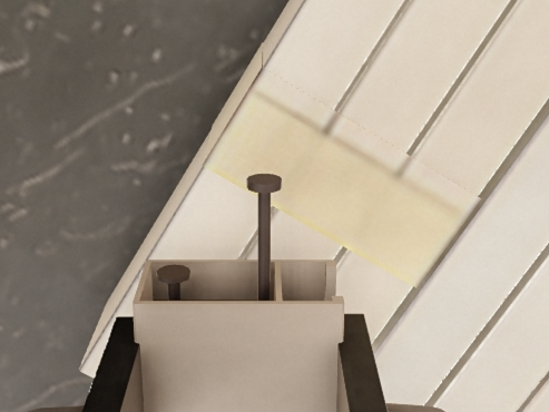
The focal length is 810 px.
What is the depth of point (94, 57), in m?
0.24
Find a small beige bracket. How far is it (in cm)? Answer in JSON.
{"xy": [203, 356], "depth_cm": 15.9}
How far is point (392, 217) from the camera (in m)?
0.20
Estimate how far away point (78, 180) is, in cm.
24.7
